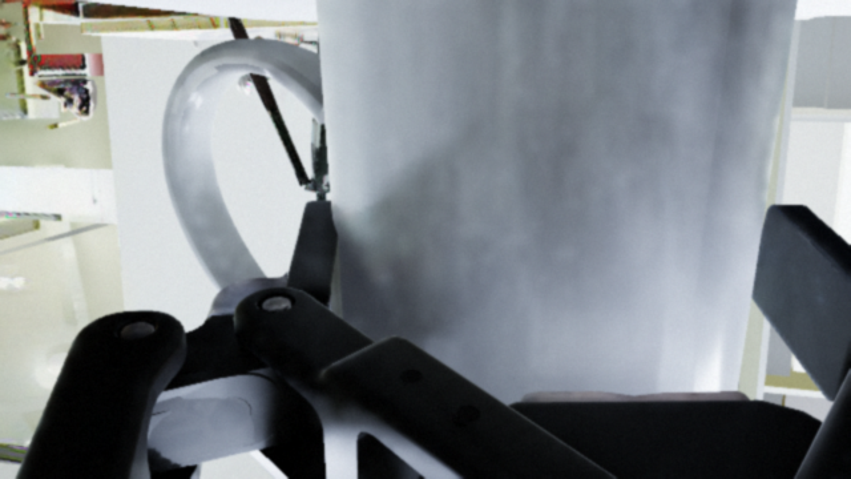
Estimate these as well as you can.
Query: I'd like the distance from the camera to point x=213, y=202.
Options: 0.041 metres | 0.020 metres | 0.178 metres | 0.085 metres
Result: 0.178 metres
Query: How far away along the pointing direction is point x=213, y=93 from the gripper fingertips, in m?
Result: 0.011 metres
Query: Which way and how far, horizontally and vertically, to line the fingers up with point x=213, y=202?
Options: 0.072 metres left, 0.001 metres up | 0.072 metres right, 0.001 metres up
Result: 0.072 metres left, 0.001 metres up
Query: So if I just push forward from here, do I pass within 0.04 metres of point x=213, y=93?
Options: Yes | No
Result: No
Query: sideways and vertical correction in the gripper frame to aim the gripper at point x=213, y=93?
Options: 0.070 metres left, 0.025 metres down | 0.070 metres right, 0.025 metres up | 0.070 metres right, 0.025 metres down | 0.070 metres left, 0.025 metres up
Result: 0.070 metres left, 0.025 metres up
